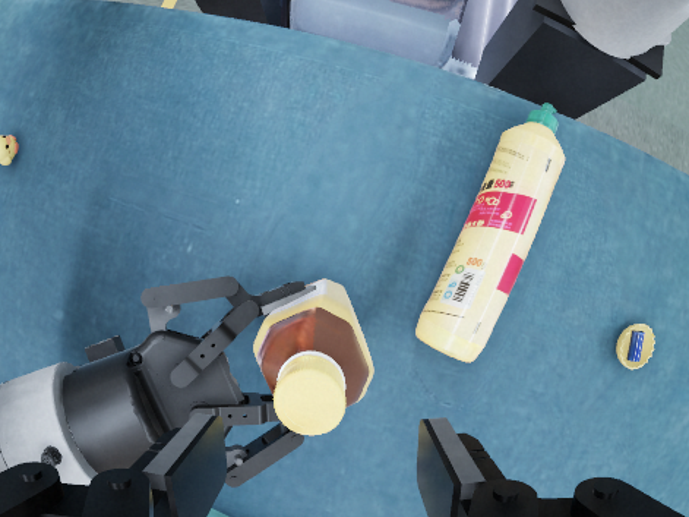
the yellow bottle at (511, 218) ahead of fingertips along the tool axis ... 7.8 in
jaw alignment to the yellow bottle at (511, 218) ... Right: 5.3 in, then up: 2.9 in
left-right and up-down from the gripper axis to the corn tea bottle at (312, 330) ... Left: 0.3 in, then up: 0.7 in
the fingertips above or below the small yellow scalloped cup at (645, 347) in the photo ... Below
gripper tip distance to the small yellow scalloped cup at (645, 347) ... 15.9 in
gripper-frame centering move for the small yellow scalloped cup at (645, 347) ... Right: 12.5 in, then down: 2.2 in
